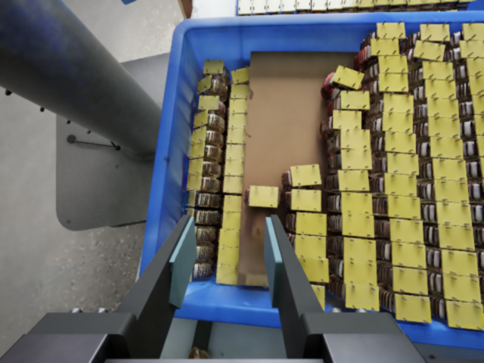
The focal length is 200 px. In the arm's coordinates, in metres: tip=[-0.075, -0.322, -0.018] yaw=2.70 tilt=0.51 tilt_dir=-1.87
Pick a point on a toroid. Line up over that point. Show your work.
Toroid: pixel (465, 268)
Spot straight below the gripper: (240, 227)
Gap right in the image ≈ 0.176 m
Gap up in the image ≈ -0.028 m
Image right, in the arm's axes = (cos(yaw), sin(yaw)) = (cos(2.70), sin(2.70)) = (-0.904, 0.427)
Image up, in the arm's axes = (-sin(yaw), cos(yaw)) = (-0.427, -0.904)
Move = gap right · image right + gap up · image up = 0.176 · (-0.904, 0.427) + (-0.028) · (-0.427, -0.904) = (-0.147, 0.100) m
New position = tip + move = (-0.075, -0.322) + (-0.147, 0.100) = (-0.222, -0.222) m
Length of the move = √((-0.147)² + 0.100²) = 0.178 m
Lined up before the move (within 0.02 m)? 0.178 ≥ 0.02, so no
